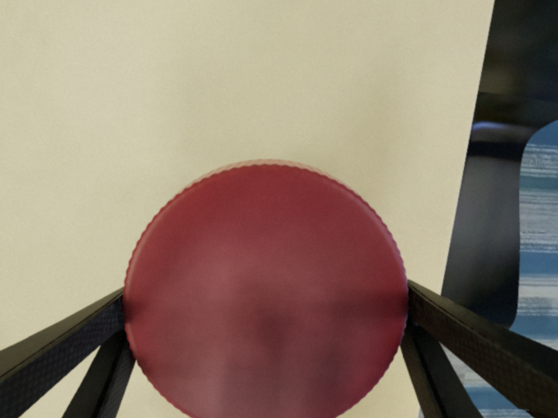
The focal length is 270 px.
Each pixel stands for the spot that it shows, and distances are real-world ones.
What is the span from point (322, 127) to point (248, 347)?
134 millimetres

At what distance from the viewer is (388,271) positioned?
3.37 inches

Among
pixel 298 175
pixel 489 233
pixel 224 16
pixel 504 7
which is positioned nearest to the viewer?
pixel 298 175

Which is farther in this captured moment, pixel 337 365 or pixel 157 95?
pixel 157 95

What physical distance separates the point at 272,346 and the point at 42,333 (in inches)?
2.34

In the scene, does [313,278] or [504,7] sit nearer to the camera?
[313,278]

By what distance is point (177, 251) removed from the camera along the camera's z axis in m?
0.082

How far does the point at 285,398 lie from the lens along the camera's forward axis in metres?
0.090

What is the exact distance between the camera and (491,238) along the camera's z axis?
527mm

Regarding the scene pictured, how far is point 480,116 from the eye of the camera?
18.05 inches

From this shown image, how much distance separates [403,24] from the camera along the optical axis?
164 millimetres

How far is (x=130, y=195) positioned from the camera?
17.6 centimetres

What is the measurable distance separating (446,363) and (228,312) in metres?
0.067

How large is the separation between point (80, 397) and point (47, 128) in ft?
0.530

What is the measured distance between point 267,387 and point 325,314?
30 millimetres

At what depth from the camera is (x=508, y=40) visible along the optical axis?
267mm

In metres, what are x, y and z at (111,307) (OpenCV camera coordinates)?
(-0.048, 0.028, 0.079)

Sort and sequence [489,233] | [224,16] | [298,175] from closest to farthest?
[298,175], [224,16], [489,233]

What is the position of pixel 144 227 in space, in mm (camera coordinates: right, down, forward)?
(-88, 12, 180)

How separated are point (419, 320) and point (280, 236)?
0.049m

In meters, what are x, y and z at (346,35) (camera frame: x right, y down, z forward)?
(0.041, -0.105, 0.164)

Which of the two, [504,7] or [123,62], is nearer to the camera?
[123,62]

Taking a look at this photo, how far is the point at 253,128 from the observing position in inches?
6.76
